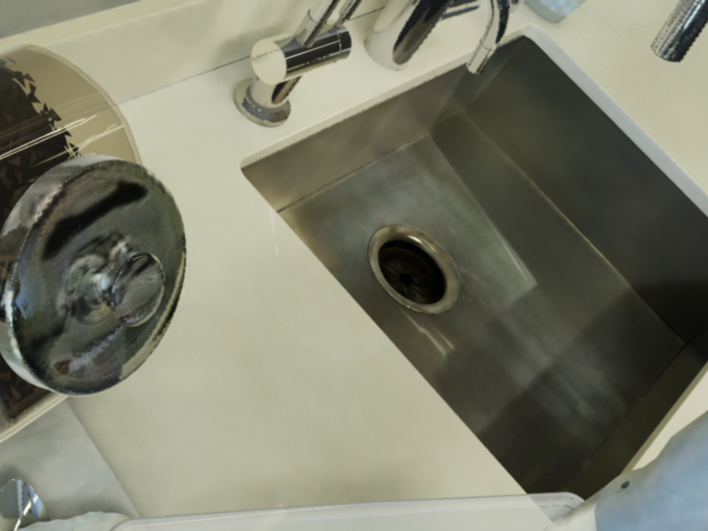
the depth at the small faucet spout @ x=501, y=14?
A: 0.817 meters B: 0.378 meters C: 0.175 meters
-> A
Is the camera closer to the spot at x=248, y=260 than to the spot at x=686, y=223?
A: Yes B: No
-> A
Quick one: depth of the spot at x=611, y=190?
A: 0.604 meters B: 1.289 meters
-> B
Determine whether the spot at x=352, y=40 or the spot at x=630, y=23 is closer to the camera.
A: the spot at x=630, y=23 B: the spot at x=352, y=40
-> B
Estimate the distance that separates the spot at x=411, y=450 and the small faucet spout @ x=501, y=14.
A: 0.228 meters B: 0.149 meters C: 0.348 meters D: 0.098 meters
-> C
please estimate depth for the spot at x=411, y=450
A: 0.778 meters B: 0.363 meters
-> A
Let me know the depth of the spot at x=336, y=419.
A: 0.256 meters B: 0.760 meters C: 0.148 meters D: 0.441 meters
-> B
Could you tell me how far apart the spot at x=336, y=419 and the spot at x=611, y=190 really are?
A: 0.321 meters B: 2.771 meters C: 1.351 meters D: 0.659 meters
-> D
